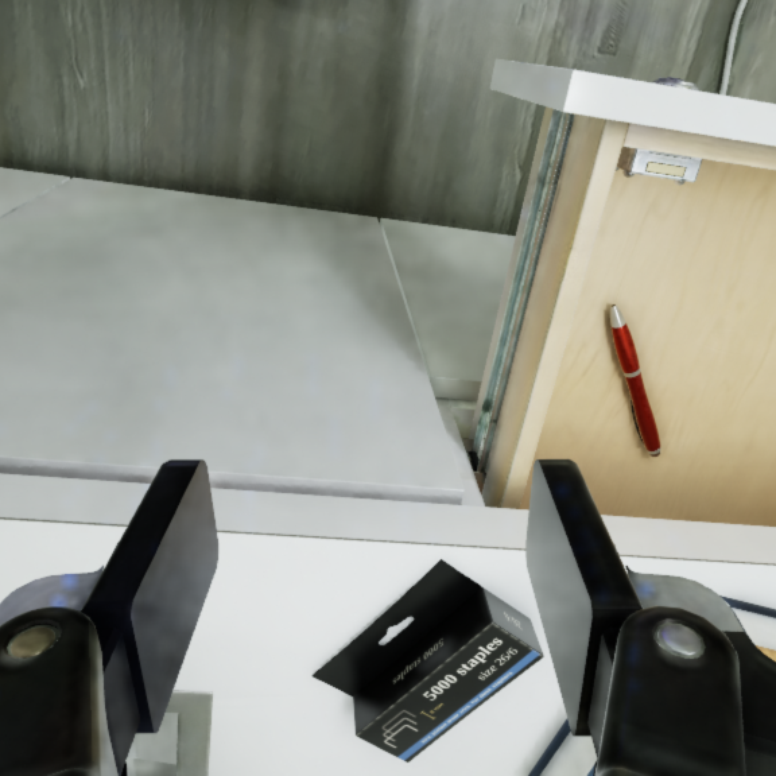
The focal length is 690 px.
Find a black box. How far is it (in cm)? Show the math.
Location: (450, 615)
Opposite edges: (355, 730), (502, 599)
Span in the image = √((502 - 355)² + (730 - 599)²) = 197 px
Actual span ≈ 11.3 cm
Distance from the camera = focal length × actual span / span in the image = 690 × 11.3 / 197 = 39.6 cm
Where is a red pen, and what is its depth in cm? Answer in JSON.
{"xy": [623, 330], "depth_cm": 48.6}
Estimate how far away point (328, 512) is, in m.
0.383
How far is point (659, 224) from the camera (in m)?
0.467
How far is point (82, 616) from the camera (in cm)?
7.7
